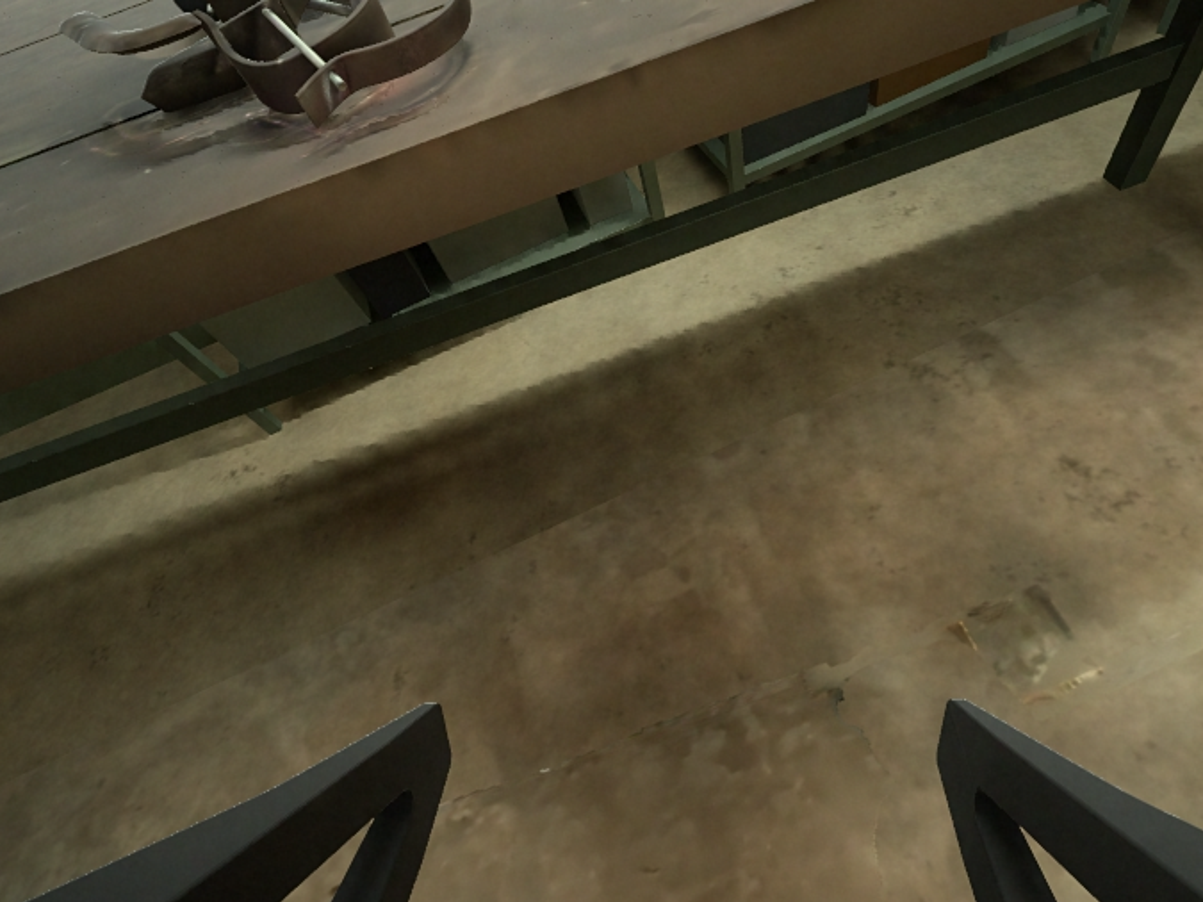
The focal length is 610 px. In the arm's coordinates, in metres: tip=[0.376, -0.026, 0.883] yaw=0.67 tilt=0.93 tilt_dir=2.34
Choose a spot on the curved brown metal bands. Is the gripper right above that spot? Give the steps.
Curved brown metal bands: pixel (346, 61)
Where the gripper would land: (782, 845)
Error right in the image ≈ -0.167 m
Error up in the image ≈ 0.302 m
Image right, in the arm's axes = (cos(yaw), sin(yaw)) = (cos(0.67), sin(0.67)) = (0.784, 0.621)
Image up, in the arm's axes = (-sin(yaw), cos(yaw)) = (-0.621, 0.784)
Move = error right · image right + error up · image up = -0.167 · (0.784, 0.621) + 0.302 · (-0.621, 0.784) = (-0.318, 0.133) m
Goal = tip + move = (0.376, -0.026) + (-0.318, 0.133) = (0.058, 0.107) m
Length of the move = √((-0.318)² + 0.133²) = 0.345 m
Lined up (within 0.02 m)? 0.345 ≥ 0.02, so no
